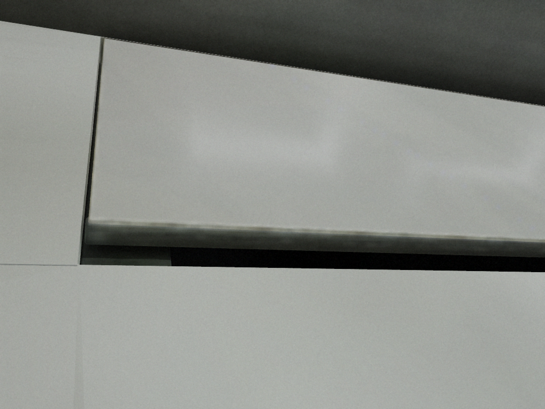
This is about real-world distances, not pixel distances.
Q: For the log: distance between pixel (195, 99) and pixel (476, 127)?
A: 0.167 meters
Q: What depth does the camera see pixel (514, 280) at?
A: 0.179 meters
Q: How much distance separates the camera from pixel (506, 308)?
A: 0.165 meters
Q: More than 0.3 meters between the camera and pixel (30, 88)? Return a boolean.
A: false
